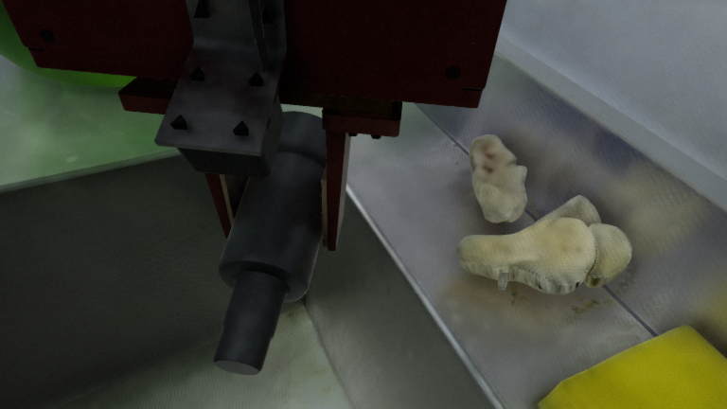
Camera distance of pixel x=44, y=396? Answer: ~363 millimeters.
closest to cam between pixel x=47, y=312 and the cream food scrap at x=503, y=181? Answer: The cream food scrap at x=503, y=181.
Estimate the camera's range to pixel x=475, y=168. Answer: ~253 millimeters.
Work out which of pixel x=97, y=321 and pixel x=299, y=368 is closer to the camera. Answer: Pixel x=97, y=321.
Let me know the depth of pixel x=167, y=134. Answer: ~105 millimeters.
